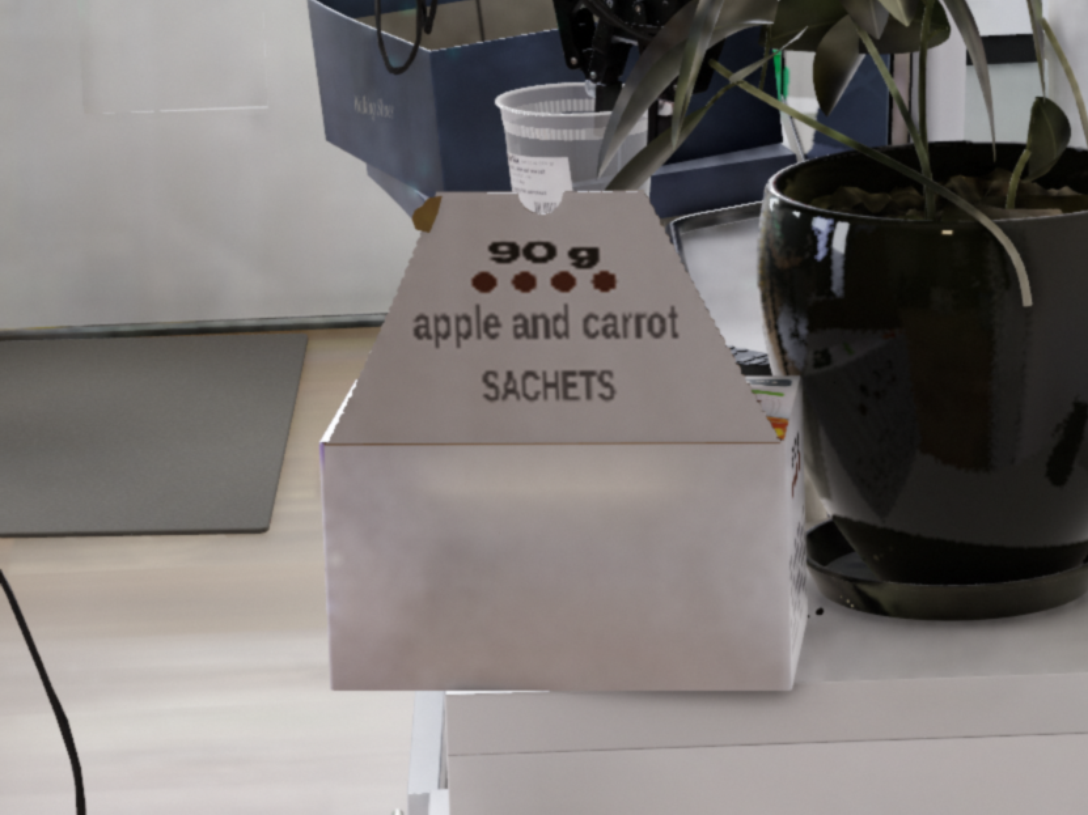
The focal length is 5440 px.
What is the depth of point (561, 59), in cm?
395.5
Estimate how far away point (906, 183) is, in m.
3.131
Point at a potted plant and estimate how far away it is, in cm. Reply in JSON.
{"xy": [968, 258], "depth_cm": 291.7}
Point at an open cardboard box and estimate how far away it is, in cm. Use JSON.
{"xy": [511, 555], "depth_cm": 287.0}
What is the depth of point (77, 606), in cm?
517.5
